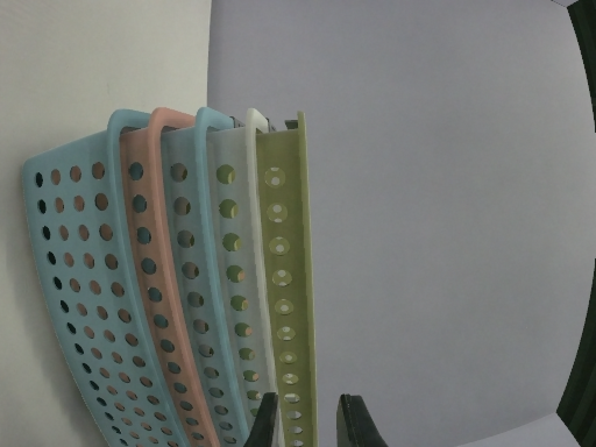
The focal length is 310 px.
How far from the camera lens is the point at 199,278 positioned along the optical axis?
134 millimetres

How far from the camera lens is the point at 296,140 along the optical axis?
0.123 m

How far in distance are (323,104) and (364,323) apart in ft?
1.370

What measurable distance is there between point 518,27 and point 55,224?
873 mm

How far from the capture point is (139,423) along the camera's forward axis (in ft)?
0.509

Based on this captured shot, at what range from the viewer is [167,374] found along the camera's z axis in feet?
0.477

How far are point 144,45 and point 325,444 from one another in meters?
0.831

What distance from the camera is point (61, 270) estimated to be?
134 millimetres

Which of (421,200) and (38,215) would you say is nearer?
(38,215)

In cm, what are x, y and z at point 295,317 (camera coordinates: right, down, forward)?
(-0.1, 4.4, 13.9)

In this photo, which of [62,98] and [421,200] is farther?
[421,200]

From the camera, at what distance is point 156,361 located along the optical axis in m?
0.139

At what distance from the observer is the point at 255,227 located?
0.125 metres

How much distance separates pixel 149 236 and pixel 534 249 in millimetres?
720

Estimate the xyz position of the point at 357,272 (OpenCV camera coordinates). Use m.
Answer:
(0.110, 0.091, 0.551)

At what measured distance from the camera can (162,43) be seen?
12.00 inches

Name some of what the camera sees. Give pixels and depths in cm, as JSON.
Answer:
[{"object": "white container", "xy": [246, 197], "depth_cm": 12.8}, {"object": "pink container", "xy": [160, 245], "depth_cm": 12.4}, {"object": "green container", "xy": [298, 239], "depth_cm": 13.1}, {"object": "blue container", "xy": [204, 256], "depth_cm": 13.2}]
